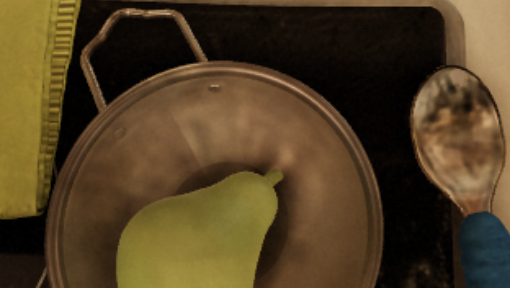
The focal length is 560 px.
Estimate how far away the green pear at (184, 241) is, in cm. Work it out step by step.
True size ≈ 3.7 cm
Endpoints: (127, 224), (256, 264)
Apparent size = √((256 - 127)² + (264 - 224)²) = 135 px
Depth = focal length · true size / apparent size = 560 · 3.7 / 135 = 15.3 cm
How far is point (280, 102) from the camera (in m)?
0.177
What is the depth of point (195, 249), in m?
0.143
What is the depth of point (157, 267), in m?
0.142
